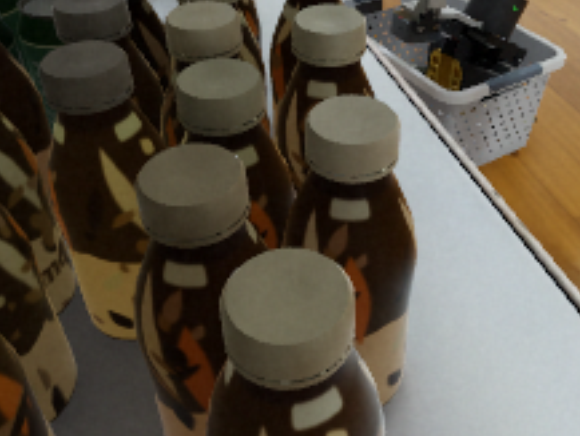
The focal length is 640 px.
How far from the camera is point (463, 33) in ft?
2.059

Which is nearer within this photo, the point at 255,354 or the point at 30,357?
the point at 255,354

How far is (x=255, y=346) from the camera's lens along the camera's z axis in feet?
0.530

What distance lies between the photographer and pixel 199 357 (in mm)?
230

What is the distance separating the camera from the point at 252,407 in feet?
0.595

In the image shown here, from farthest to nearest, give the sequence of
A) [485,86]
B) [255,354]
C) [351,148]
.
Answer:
[485,86] → [351,148] → [255,354]

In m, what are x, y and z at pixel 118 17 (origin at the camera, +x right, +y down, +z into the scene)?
(-0.083, -0.099, 0.311)

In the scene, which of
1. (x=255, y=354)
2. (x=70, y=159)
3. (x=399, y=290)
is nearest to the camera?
(x=255, y=354)

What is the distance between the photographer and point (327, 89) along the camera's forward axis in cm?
29.9

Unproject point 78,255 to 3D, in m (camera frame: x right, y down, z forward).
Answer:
(-0.098, 0.016, 0.316)

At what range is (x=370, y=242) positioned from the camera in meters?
0.242

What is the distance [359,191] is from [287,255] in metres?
0.062

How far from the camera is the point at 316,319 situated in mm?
165

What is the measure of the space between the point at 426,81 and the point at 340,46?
1.067ft

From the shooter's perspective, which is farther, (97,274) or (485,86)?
(485,86)

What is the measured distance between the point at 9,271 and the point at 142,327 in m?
0.066

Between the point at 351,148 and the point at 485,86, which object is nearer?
the point at 351,148

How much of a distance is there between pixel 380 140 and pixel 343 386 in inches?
3.28

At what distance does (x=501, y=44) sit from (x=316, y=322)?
521 millimetres

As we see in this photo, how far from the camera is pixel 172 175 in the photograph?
0.691 ft

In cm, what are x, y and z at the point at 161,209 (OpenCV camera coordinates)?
(-3.8, -0.3, 20.0)

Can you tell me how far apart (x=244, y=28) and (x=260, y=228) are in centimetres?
14.1

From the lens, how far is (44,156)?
0.376m
